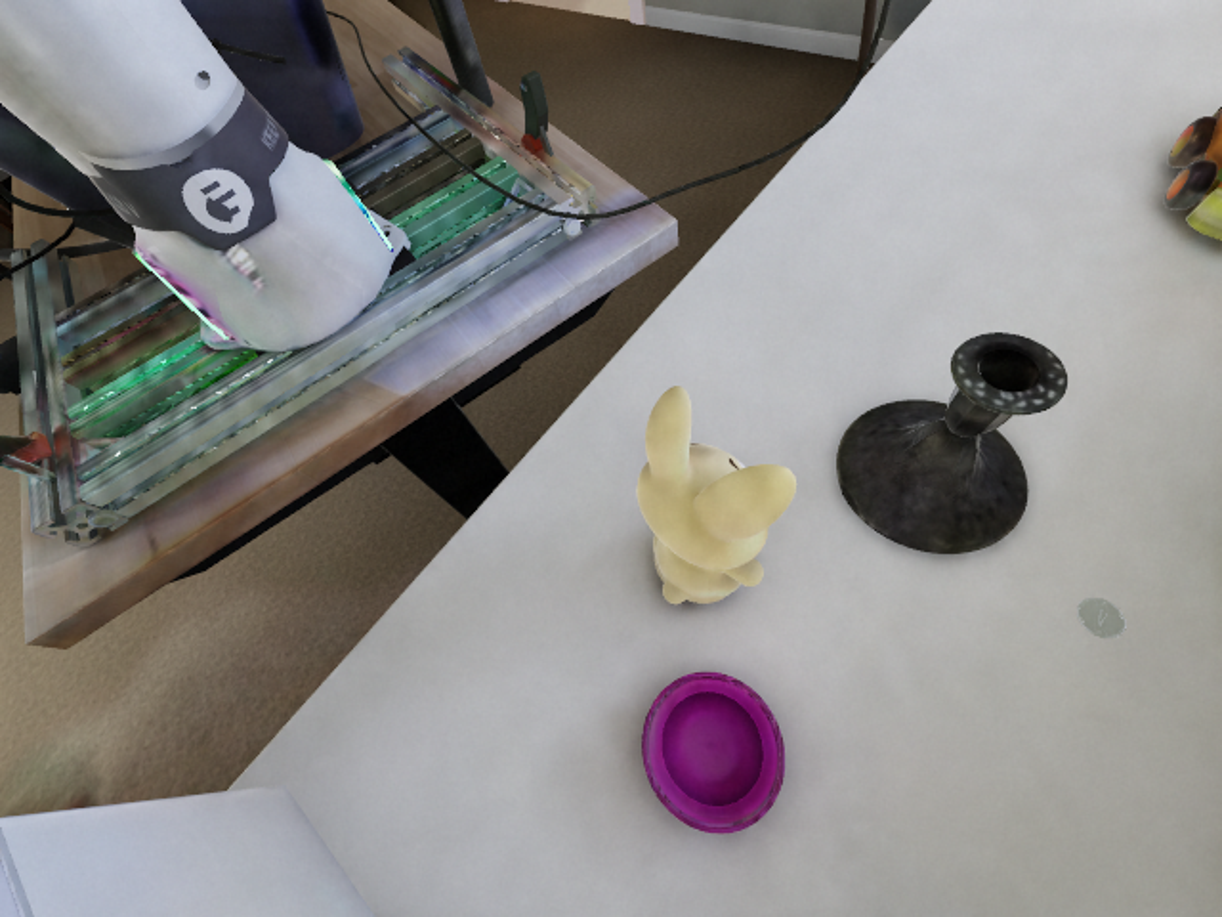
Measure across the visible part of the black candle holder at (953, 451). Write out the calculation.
Physical span ≈ 11.2 cm
Opposite edges: (907, 547), (981, 334)
Apparent span = √((981 − 907)² + (547 − 334)²) = 225 px
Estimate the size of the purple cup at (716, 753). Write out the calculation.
Physical span ≈ 5.9 cm
Opposite edges: (641, 753), (784, 753)
Apparent span = 784 − 641 = 143 px
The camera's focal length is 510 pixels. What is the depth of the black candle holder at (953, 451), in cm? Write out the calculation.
Depth = focal length × physical span / apparent span = 510 × 11.2 / 225 = 25.4 cm
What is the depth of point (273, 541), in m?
1.38
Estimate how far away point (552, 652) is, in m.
0.28
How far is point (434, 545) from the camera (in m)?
1.29
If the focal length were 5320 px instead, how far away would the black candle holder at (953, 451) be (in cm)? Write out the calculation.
Depth = focal length × physical span / apparent span = 5320 × 11.2 / 225 = 264.8 cm
